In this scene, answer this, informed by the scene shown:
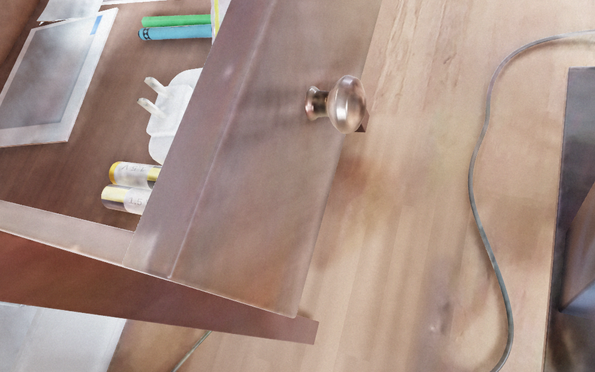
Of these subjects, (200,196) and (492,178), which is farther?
(492,178)

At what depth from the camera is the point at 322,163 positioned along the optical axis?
0.687 ft

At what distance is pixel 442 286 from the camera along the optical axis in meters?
0.680

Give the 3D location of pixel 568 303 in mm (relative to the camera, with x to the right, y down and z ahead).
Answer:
(291, 126, 443)

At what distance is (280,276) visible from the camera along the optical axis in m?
0.183

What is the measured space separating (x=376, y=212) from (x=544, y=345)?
34.0cm

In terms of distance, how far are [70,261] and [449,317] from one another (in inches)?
22.37

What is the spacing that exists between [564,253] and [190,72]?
0.513 m

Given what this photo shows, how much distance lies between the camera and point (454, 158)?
0.753 meters

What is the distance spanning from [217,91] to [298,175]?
59 millimetres

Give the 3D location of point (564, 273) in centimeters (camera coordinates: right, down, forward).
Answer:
(32.0, 10.5, 49.4)

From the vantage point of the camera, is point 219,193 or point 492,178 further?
point 492,178

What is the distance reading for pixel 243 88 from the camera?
14.1cm

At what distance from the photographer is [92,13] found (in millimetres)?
306

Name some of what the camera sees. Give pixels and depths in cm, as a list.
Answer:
- grey picture card (69, 54): 32.0 cm

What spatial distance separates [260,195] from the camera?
159 mm

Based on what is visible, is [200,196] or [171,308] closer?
[200,196]

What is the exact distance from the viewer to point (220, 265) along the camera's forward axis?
0.142 metres
